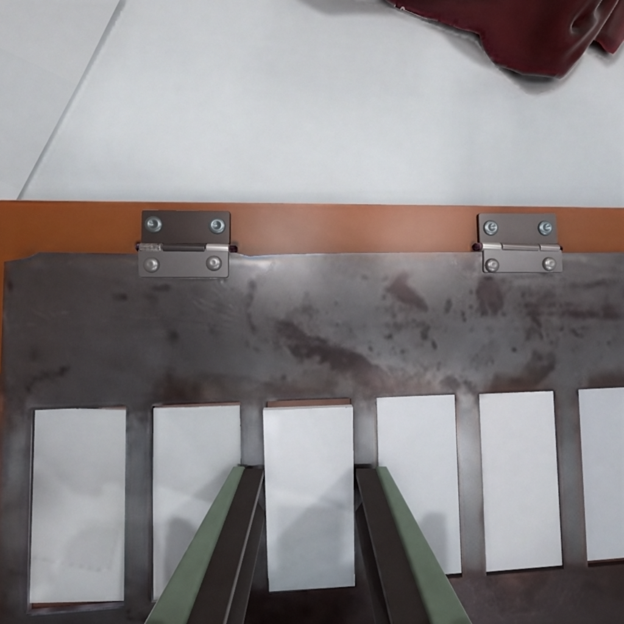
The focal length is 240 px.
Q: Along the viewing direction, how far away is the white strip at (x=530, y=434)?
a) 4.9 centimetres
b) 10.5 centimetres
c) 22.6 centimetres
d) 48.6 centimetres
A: b
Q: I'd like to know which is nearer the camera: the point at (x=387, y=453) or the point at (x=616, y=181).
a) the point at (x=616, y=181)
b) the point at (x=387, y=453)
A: b
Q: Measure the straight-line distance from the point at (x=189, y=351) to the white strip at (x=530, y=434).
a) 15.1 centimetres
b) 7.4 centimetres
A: a
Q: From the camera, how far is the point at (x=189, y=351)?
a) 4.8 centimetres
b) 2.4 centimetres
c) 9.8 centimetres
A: c
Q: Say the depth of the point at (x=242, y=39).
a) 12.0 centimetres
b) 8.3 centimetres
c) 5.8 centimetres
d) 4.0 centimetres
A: a
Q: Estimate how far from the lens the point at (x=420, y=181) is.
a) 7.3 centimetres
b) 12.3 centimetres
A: b
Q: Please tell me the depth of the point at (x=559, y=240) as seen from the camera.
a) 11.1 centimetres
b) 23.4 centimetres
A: a
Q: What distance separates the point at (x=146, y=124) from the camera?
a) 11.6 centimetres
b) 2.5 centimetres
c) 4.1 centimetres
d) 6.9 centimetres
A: a
